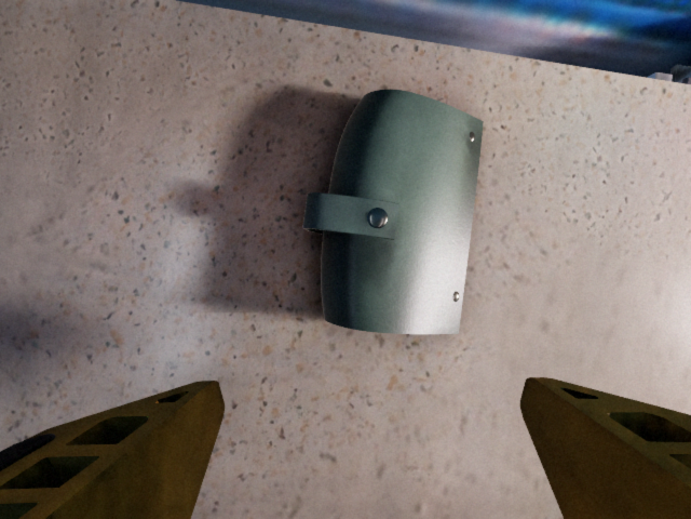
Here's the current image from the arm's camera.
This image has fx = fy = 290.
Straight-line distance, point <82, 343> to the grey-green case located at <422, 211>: 7in.
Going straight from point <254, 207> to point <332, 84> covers 3in.
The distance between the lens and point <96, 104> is 6in.
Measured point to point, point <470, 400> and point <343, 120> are 6in apart.
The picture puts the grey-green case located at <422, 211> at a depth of 5in.
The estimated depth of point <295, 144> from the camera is 6in.
